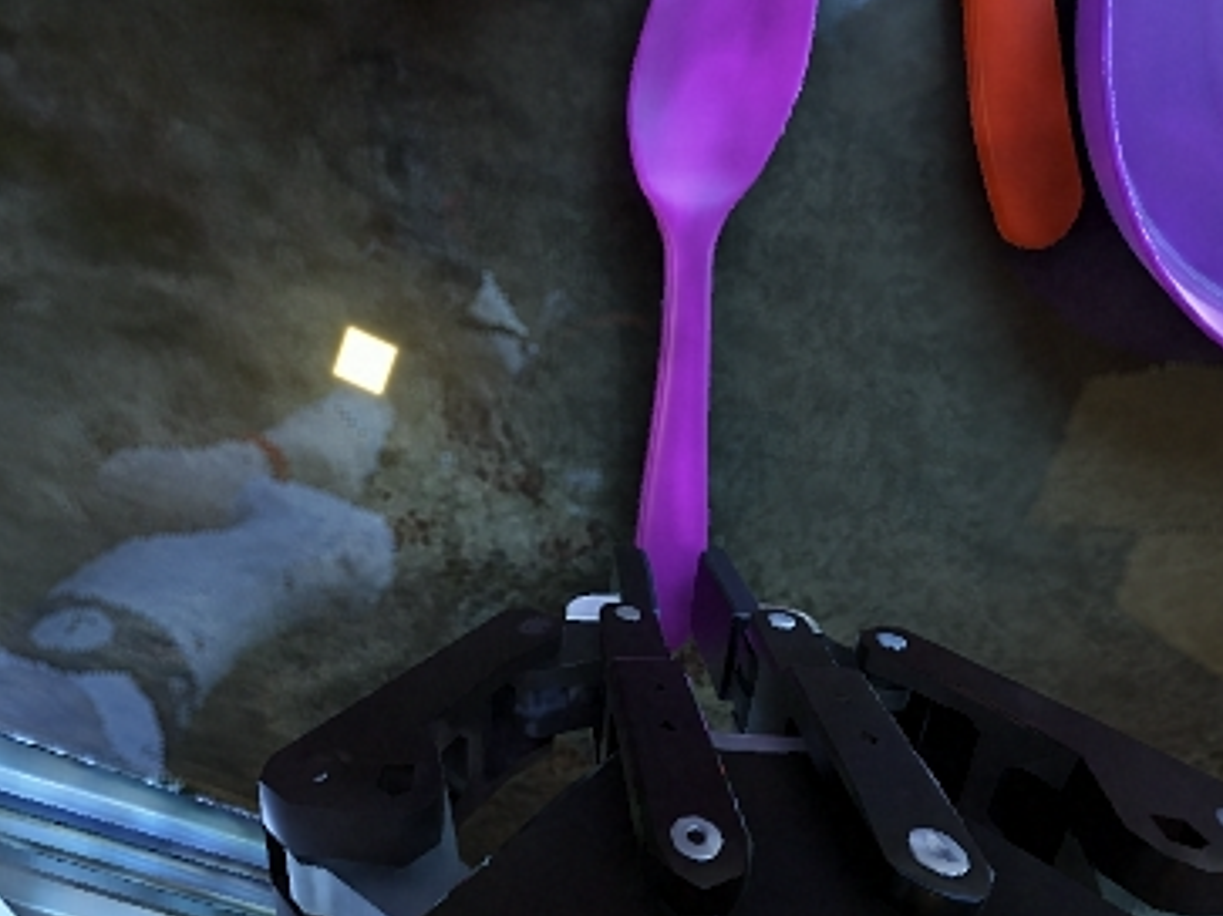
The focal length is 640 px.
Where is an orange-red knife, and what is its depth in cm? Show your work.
Location: (1022, 146)
Opposite edges: (971, 91), (1064, 78)
Size in the image = √((1064 - 971)² + (91 - 78)²) = 94 px
True size ≈ 1.8 cm
Distance from the camera = focal length · true size / size in the image = 640 · 1.8 / 94 = 12.3 cm
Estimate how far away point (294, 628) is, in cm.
19.1
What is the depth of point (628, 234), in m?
0.144
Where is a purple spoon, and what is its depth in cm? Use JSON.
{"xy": [756, 28], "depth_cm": 12.1}
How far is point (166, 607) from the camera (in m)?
0.190
